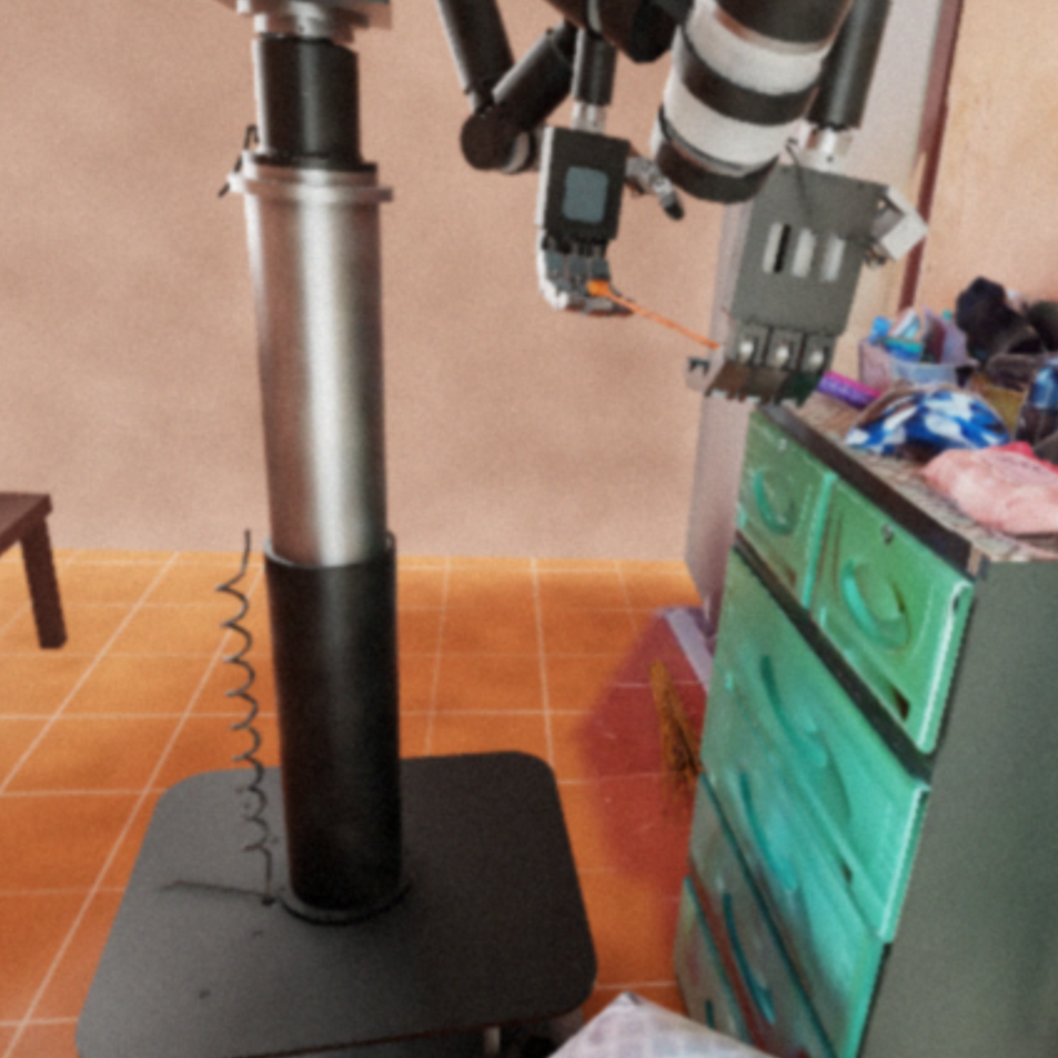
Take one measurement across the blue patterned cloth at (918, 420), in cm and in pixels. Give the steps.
True size ≈ 16.0 cm
Edges: (855, 420), (1003, 420)
Size in the image = 1003 - 855 = 148 px
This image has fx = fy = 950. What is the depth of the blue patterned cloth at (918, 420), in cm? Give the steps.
Distance = focal length * true size / size in the image = 950 * 16.0 / 148 = 102.7 cm
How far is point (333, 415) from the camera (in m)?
1.046
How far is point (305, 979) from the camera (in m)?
1.214
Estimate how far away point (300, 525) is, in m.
1.092
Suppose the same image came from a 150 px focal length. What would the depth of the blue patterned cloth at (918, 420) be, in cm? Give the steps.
Distance = focal length * true size / size in the image = 150 * 16.0 / 148 = 16.2 cm
